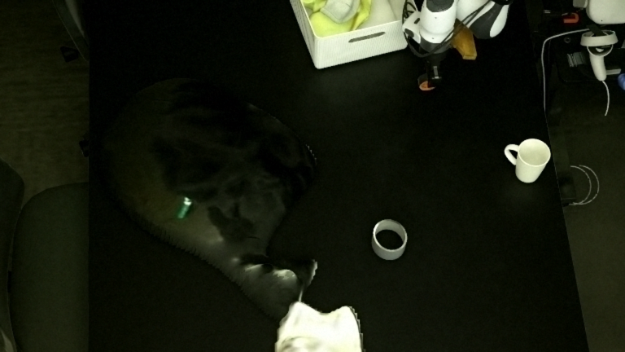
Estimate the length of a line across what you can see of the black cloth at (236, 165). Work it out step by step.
True size ≈ 43.7 cm
Edges: (179, 248), (271, 116)
Apparent size = √((271 − 179)² + (248 − 116)²) = 161 px
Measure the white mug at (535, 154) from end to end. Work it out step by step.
True size ≈ 9.7 cm
Edges: (516, 165), (549, 148)
Apparent size = √((549 − 516)² + (165 − 148)²) = 37 px
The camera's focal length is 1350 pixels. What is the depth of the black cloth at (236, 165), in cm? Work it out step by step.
Depth = focal length × true size ÷ apparent size = 1350 × 43.7 ÷ 161 = 366.4 cm
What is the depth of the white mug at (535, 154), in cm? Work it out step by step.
Depth = focal length × true size ÷ apparent size = 1350 × 9.7 ÷ 37 = 353.9 cm
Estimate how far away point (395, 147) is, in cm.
357.4
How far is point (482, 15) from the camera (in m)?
3.335
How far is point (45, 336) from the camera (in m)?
3.474
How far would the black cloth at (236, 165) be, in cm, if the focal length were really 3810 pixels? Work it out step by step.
Depth = focal length × true size ÷ apparent size = 3810 × 43.7 ÷ 161 = 1034.1 cm
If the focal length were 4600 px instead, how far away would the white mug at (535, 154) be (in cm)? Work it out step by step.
Depth = focal length × true size ÷ apparent size = 4600 × 9.7 ÷ 37 = 1205.9 cm
